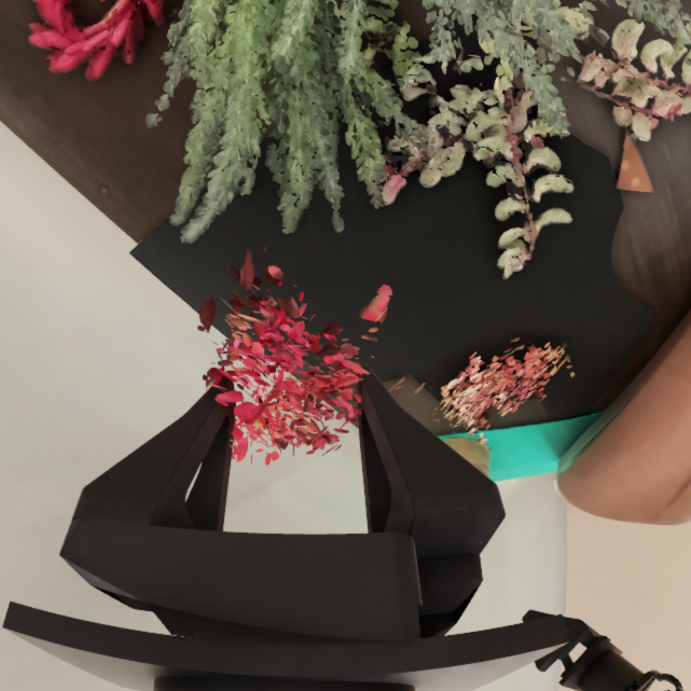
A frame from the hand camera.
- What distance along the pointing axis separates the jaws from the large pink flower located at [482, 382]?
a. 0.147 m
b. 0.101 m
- a. 0.147 m
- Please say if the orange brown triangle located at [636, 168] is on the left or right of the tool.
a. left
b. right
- b. right
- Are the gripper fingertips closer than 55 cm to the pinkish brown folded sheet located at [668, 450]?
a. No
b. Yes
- b. Yes
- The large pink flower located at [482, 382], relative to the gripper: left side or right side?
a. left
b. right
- b. right
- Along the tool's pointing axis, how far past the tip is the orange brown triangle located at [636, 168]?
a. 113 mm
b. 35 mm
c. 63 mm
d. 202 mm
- a. 113 mm
